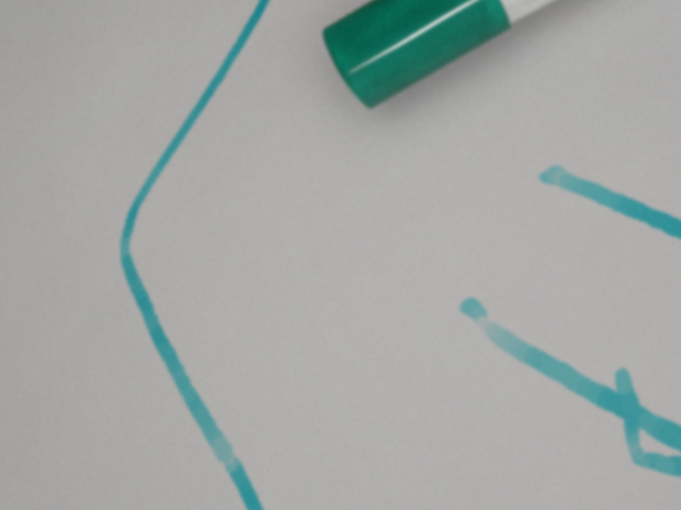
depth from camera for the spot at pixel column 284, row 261 7.0 inches
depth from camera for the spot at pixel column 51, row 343 7.7 inches
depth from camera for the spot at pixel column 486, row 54 6.8 inches
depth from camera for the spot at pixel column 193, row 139 7.8 inches
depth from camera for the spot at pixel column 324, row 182 7.1 inches
